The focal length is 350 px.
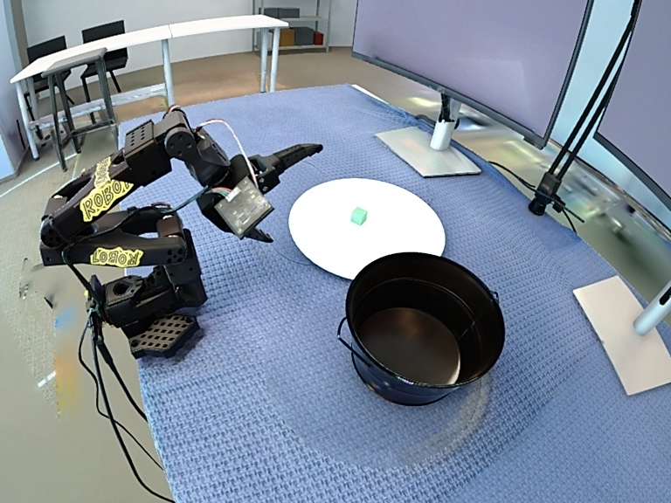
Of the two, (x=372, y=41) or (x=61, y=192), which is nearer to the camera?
(x=61, y=192)

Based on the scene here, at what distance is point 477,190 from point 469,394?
0.452 m

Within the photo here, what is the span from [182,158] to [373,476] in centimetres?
33.5

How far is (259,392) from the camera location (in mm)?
347

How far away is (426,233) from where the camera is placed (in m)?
0.550

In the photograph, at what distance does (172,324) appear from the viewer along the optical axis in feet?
1.189

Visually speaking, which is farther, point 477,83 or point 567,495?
point 477,83

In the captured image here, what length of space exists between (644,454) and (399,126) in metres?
0.881

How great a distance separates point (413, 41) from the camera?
2.045 ft

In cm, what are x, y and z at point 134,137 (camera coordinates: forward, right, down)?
(24.2, -16.5, -9.3)

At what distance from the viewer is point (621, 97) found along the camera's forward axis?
1.264 ft

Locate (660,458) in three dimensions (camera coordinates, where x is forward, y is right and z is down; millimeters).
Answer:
(269, 451, 288)

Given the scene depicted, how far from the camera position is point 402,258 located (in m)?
0.397

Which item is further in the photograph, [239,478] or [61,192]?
[239,478]

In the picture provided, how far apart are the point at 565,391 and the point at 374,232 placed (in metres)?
0.369

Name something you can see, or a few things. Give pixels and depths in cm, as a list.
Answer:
- black pot (397, 318): 43.0 cm
- monitor (525, 72): 46.6 cm

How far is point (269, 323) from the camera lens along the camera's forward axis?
41.2 cm

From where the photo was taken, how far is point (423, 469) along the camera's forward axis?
0.972 ft
